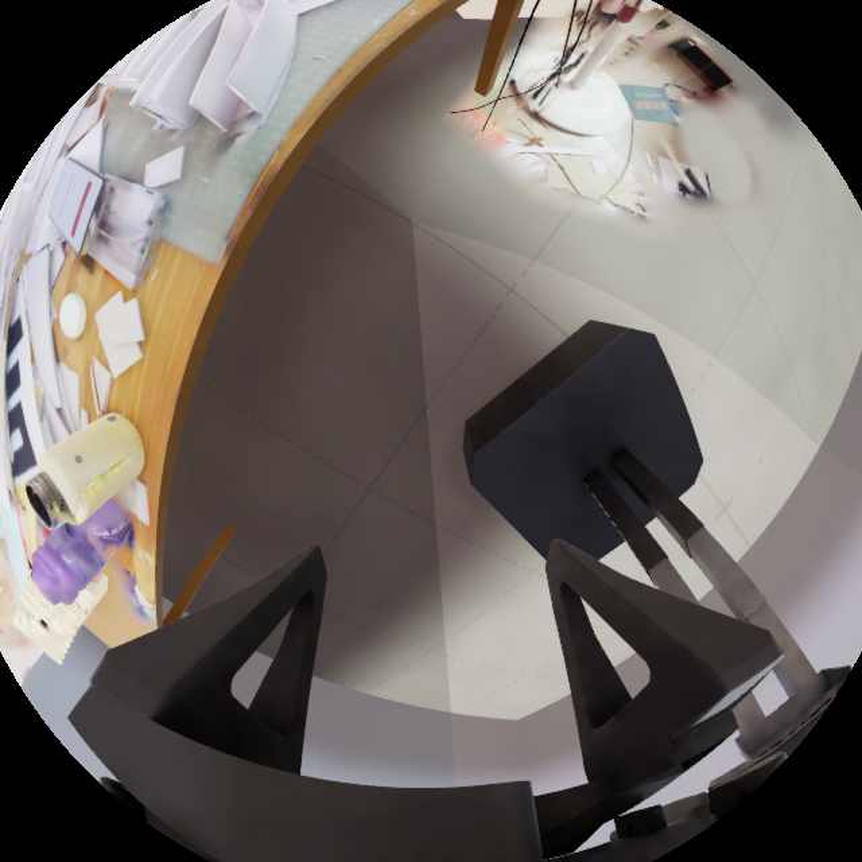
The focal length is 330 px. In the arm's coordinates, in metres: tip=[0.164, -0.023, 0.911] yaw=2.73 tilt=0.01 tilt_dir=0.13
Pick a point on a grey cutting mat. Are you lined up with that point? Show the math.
Grey cutting mat: at (225, 195)
Going straight down, the gripper lands at: (429, 325)
Error right in the image: about -0.154 m
Error up in the image: about 0.180 m
Image right, in the arm's axes = (cos(yaw), sin(yaw)) = (cos(2.73), sin(2.73)) = (-0.916, 0.400)
Image up, in the arm's axes = (-sin(yaw), cos(yaw)) = (-0.400, -0.916)
Move = error right * image right + error up * image up = -0.154 * (-0.916, 0.400) + 0.180 * (-0.400, -0.916) = (0.069, -0.226) m
New position = tip + move = (0.164, -0.023) + (0.069, -0.226) = (0.233, -0.249) m
Length of the move = sqrt(0.069^2 + (-0.226)^2) = 0.236 m
Lined up (within 0.02 m)? 0.236 >= 0.02, so no
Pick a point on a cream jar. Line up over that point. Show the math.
Cream jar: at (93, 455)
Going straight down, the gripper lands at: (429, 325)
Error right in the image: about -0.303 m
Error up in the image: about -0.008 m
Image right, in the arm's axes = (cos(yaw), sin(yaw)) = (cos(2.73), sin(2.73)) = (-0.916, 0.400)
Image up, in the arm's axes = (-sin(yaw), cos(yaw)) = (-0.400, -0.916)
Move = error right * image right + error up * image up = -0.303 * (-0.916, 0.400) + (-0.008) * (-0.400, -0.916) = (0.281, -0.114) m
New position = tip + move = (0.164, -0.023) + (0.281, -0.114) = (0.445, -0.137) m
Length of the move = sqrt(0.281^2 + (-0.114)^2) = 0.303 m
Lined up to begin with (within 0.02 m)? 0.303 >= 0.02, so no
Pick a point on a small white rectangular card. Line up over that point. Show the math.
Small white rectangular card: at (174, 167)
Going straight down, the gripper lands at: (429, 325)
Error right in the image: about -0.210 m
Error up in the image: about 0.226 m
Image right, in the arm's axes = (cos(yaw), sin(yaw)) = (cos(2.73), sin(2.73)) = (-0.916, 0.400)
Image up, in the arm's axes = (-sin(yaw), cos(yaw)) = (-0.400, -0.916)
Move = error right * image right + error up * image up = -0.210 * (-0.916, 0.400) + 0.226 * (-0.400, -0.916) = (0.102, -0.291) m
New position = tip + move = (0.164, -0.023) + (0.102, -0.291) = (0.266, -0.314) m
Length of the move = sqrt(0.102^2 + (-0.291)^2) = 0.308 m
Lined up to begin with (within 0.02 m)? 0.308 >= 0.02, so no
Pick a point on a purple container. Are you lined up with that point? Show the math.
Purple container: at (77, 546)
Going straight down, the gripper lands at: (429, 325)
Error right in the image: about -0.407 m
Error up in the image: about -0.113 m
Image right, in the arm's axes = (cos(yaw), sin(yaw)) = (cos(2.73), sin(2.73)) = (-0.916, 0.400)
Image up, in the arm's axes = (-sin(yaw), cos(yaw)) = (-0.400, -0.916)
Move = error right * image right + error up * image up = -0.407 * (-0.916, 0.400) + (-0.113) * (-0.400, -0.916) = (0.418, -0.059) m
New position = tip + move = (0.164, -0.023) + (0.418, -0.059) = (0.582, -0.082) m
Length of the move = sqrt(0.418^2 + (-0.059)^2) = 0.422 m
Lined up (within 0.02 m)? 0.422 >= 0.02, so no
